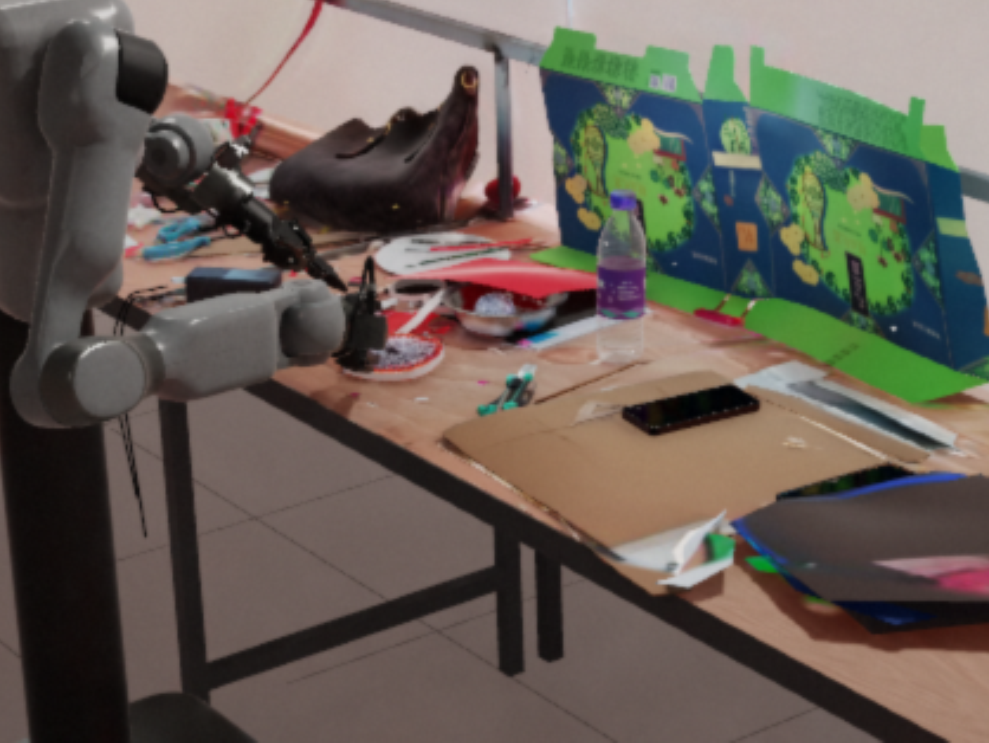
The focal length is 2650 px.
Which has more distance from the camera: the pale flat strip @ 774,382 or the dark grey card sheet @ 931,524?

pale flat strip

what depth is the green blue box @ 862,242 at
[metres] Leave out the unit.

3.37

To pick up the clear water bottle @ 625,278, how wide is it across? [metres] Leave out the unit.

0.06

I'd like the real length of the clear water bottle @ 625,278, please. [metres] Leave out the unit.

0.20

